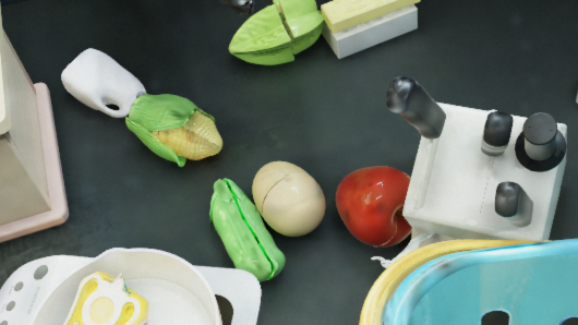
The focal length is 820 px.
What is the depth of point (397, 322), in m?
0.372
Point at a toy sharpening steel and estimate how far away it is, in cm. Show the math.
Pixel: (538, 132)
Endpoints: (520, 133), (564, 154)
Size in pixels = √((564 - 520)² + (154 - 133)²) = 49 px
True size ≈ 2.4 cm
Distance from the camera = focal length · true size / size in pixels = 820 · 2.4 / 49 = 40.2 cm
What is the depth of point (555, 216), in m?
0.546
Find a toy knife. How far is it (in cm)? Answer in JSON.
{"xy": [422, 112], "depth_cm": 38.8}
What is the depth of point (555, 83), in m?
0.612
